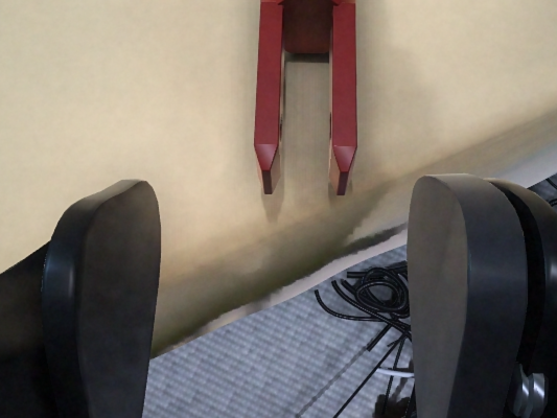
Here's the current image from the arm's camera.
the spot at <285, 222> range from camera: 6.1 inches
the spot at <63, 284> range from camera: 2.9 inches
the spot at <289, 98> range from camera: 6.3 inches
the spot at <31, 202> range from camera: 6.2 inches
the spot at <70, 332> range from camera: 2.9 inches
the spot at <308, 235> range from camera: 6.8 inches
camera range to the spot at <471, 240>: 3.0 inches
